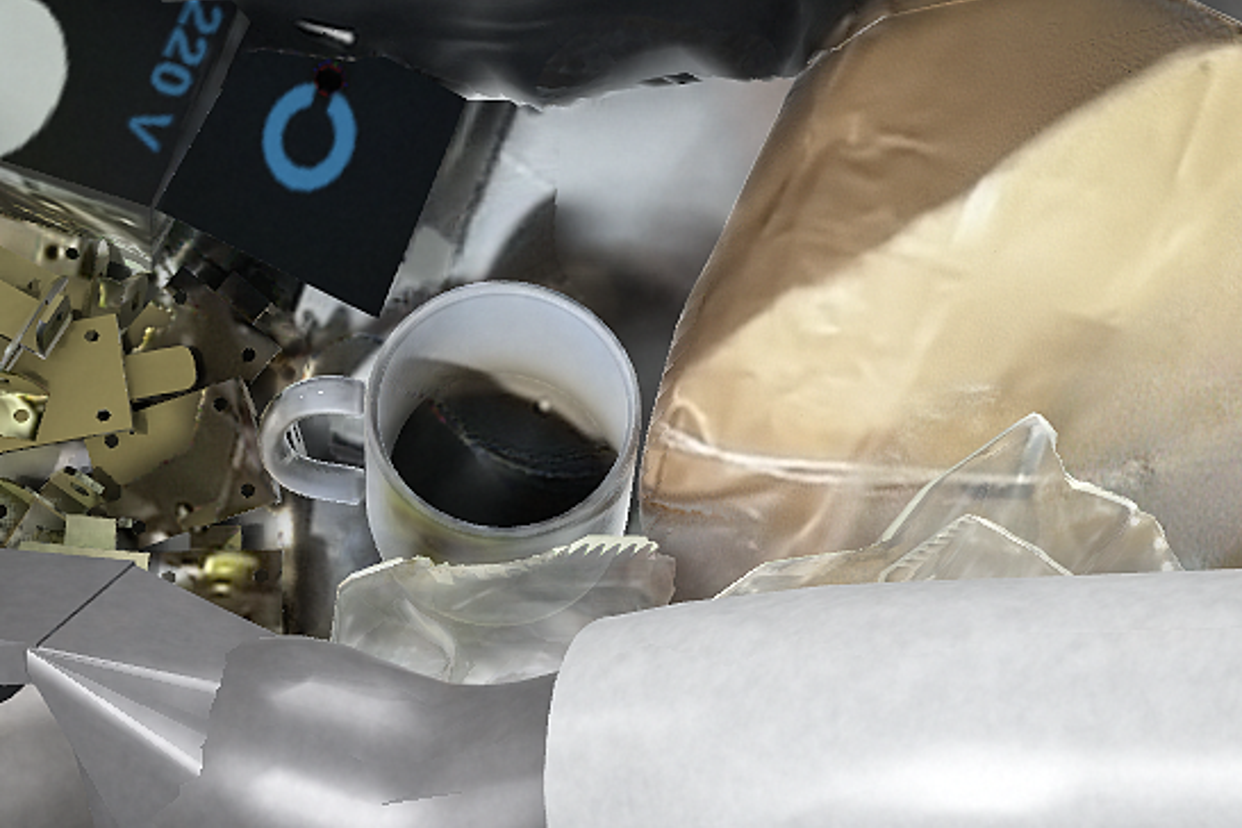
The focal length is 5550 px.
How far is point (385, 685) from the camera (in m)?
1.251
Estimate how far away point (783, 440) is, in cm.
159.3
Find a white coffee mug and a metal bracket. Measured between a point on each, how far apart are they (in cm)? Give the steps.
White coffee mug: at (483, 403), depth ≈ 169.0 cm
Metal bracket: at (30, 394), depth ≈ 167.2 cm
Difference in the image plane ≈ 13.6 cm
Depth difference = 169.0 − 167.2 = 1.8 cm
Distance = √(difference in the image plane² + depth difference²) = √(13.6² + 1.8²) = 13.7 cm
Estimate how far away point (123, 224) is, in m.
1.674
